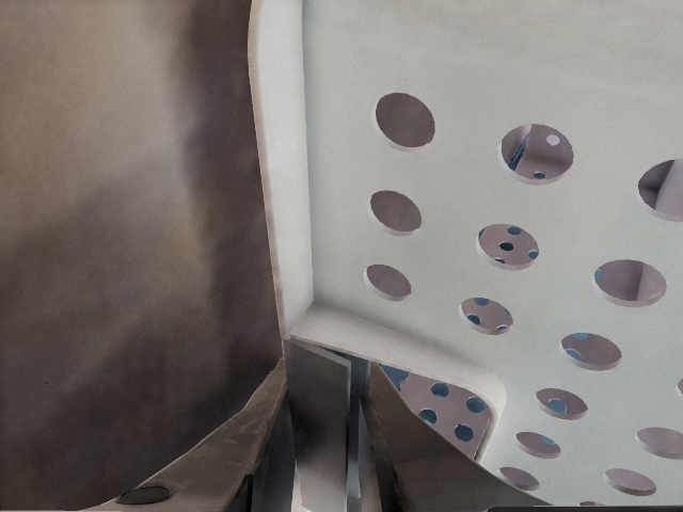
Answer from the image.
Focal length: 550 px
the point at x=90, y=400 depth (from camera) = 85 millimetres.
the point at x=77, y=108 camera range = 62 millimetres.
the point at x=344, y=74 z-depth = 67 millimetres.
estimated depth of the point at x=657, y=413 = 81 millimetres.
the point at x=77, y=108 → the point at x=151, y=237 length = 24 millimetres.
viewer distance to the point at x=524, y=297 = 78 millimetres.
